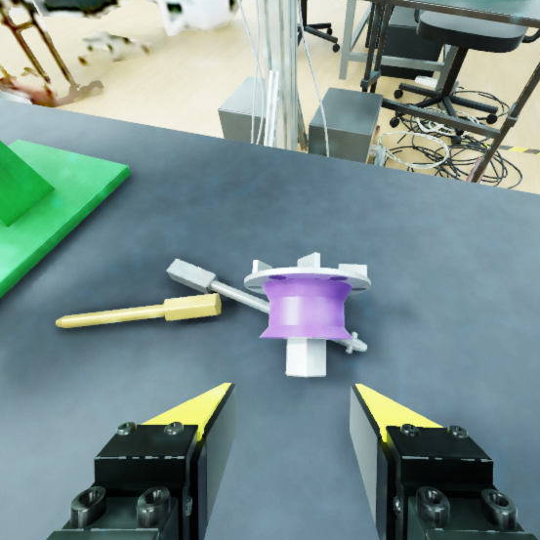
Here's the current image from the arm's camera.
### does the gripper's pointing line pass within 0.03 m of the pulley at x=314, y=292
No

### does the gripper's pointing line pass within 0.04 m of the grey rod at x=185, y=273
No

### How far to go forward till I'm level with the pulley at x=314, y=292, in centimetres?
About 3.5 cm

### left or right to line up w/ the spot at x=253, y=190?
Left

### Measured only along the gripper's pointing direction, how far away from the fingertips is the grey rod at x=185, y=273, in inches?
About 3.5 in

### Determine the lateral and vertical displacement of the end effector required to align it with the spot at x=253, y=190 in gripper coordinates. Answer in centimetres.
4.0 cm left / 12.1 cm up

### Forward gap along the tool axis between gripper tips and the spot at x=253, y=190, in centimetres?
About 15.9 cm

